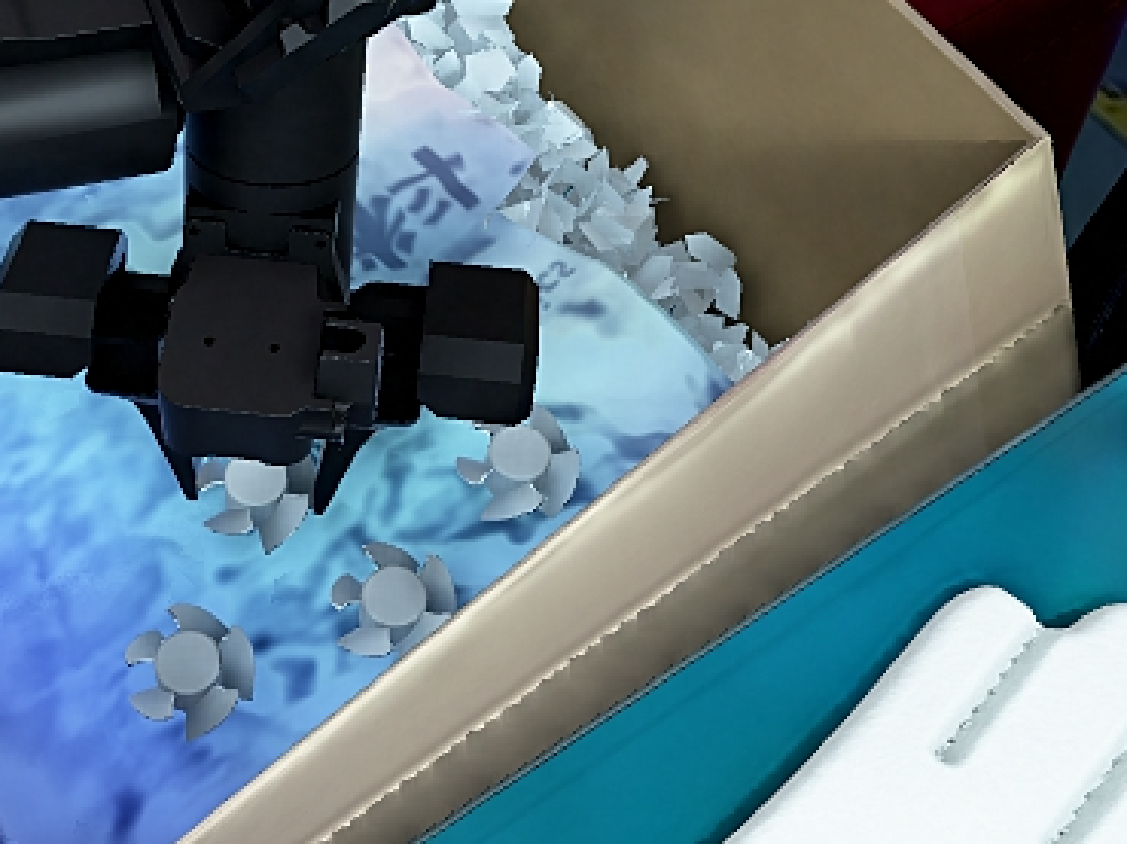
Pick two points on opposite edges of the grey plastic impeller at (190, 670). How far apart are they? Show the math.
Physical size ≈ 4.5 cm
Edges: (141, 715), (238, 628)
Apparent size = √((238 - 141)² + (715 - 628)²) = 130 px
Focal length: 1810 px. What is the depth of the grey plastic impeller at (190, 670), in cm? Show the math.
Distance from the camera = focal length × physical size / apparent size = 1810 × 4.5 / 130 = 62.7 cm
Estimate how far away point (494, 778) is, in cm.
53.7
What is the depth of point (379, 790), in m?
0.511
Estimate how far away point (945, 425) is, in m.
0.598
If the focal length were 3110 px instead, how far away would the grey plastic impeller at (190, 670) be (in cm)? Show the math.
Distance from the camera = focal length × physical size / apparent size = 3110 × 4.5 / 130 = 107.7 cm
